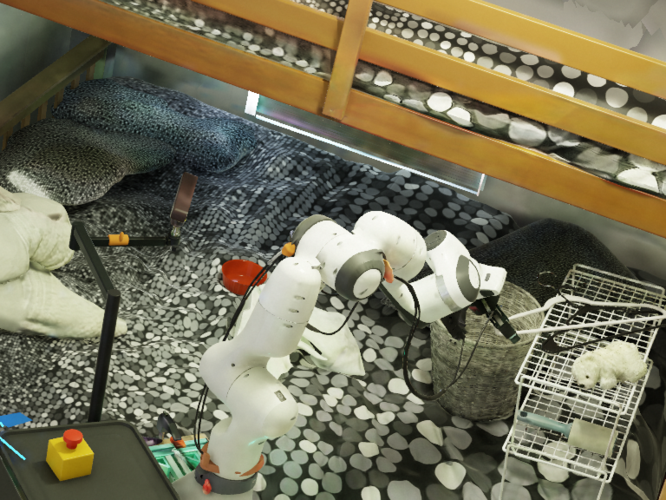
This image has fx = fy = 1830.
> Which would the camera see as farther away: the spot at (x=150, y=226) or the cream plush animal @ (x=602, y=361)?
spot at (x=150, y=226)
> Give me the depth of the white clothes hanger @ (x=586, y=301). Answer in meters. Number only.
4.32
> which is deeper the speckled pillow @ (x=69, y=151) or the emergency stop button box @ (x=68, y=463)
speckled pillow
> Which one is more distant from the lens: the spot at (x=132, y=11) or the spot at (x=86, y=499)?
spot at (x=132, y=11)
